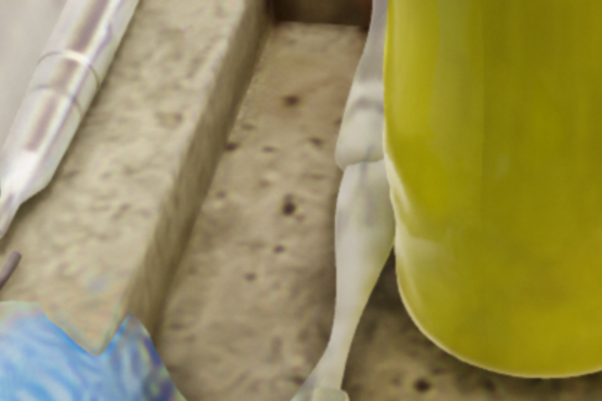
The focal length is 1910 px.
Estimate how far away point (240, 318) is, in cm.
42.8
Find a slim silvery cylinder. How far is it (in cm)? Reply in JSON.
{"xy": [49, 104], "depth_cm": 42.9}
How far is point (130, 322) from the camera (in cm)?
40.7
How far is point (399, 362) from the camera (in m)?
0.41
